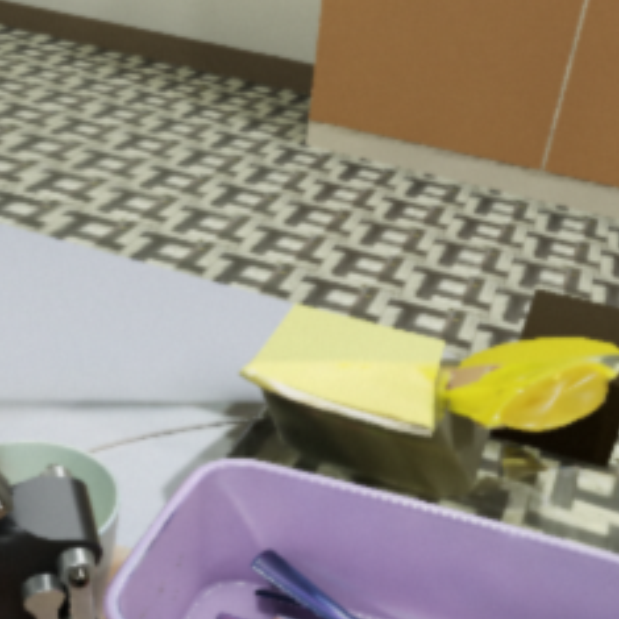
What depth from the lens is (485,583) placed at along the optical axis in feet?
1.436

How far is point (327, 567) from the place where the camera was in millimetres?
459

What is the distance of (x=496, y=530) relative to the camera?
42.6 cm

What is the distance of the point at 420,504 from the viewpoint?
0.436 m

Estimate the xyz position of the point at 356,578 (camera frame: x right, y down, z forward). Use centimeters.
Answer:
(2.5, 14.1, 45.7)

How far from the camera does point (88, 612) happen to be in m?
0.249

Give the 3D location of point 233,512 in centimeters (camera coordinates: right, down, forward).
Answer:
(-4.0, 10.6, 45.9)

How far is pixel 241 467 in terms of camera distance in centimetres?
45.0

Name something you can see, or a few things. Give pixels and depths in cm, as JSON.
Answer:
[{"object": "dark purple utensil", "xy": [285, 580], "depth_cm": 43.3}]

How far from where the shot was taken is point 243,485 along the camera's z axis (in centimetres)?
45.4

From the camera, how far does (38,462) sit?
1.395ft
